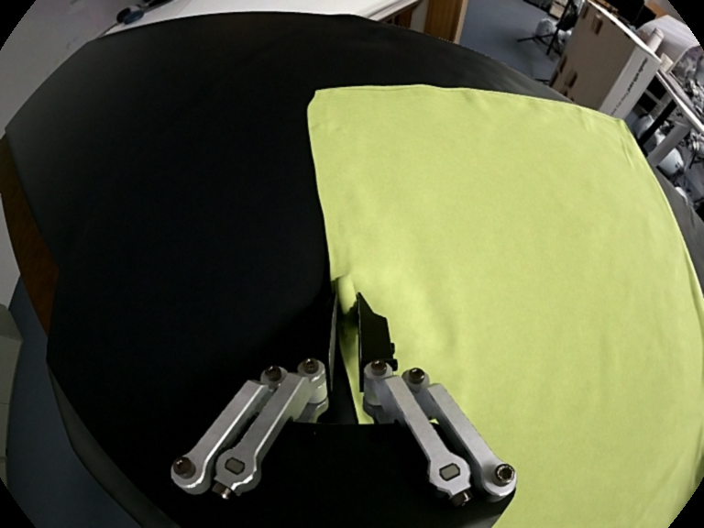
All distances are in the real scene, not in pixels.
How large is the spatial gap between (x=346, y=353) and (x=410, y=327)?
0.127ft

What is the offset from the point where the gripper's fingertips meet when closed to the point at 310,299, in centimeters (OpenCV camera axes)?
(-2.3, 0.5, 1.0)

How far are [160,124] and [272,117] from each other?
14.2 centimetres

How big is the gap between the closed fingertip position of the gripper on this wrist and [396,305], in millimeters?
29

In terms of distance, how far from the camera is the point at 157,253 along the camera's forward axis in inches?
7.12

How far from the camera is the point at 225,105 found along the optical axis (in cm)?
24.2

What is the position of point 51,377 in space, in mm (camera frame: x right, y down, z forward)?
(-283, 107, 142)

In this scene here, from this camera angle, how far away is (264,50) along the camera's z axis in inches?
11.34

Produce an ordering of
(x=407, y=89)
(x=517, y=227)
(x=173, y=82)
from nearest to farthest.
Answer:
1. (x=517, y=227)
2. (x=407, y=89)
3. (x=173, y=82)

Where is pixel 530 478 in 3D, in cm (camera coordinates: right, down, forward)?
(11.6, 14.0, 12.1)

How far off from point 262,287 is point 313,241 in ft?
0.145

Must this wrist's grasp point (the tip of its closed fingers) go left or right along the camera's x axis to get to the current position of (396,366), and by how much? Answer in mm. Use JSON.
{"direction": "right", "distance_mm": 20}

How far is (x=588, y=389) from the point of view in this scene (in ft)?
0.460

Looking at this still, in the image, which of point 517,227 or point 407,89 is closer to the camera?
point 517,227

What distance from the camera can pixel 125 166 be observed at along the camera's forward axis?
217mm

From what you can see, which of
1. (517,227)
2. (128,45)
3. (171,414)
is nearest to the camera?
(171,414)

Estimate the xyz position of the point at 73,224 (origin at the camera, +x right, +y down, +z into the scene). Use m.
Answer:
(-0.294, -0.042, 0.195)

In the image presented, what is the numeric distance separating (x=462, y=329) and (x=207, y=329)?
15.9 centimetres

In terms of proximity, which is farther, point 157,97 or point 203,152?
point 157,97

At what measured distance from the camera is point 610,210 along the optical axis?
0.646 ft

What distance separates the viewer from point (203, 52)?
0.301 m

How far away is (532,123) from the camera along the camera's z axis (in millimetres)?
234

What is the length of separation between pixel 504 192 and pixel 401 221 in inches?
3.67

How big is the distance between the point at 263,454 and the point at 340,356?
0.323ft

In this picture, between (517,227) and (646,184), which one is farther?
(646,184)

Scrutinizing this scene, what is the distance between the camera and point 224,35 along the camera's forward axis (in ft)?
1.061

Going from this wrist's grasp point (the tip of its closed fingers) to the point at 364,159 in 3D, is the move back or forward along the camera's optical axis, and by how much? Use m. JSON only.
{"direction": "forward", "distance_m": 0.047}
